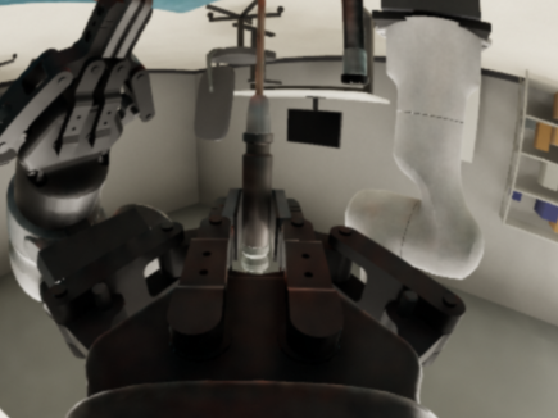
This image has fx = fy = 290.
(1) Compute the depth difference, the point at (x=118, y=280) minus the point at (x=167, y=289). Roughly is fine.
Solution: Around -2 cm, I think.
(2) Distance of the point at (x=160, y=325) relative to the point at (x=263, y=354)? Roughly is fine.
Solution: Approximately 3 cm.
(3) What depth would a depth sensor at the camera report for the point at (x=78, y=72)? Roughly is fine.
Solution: Approximately 12 cm.
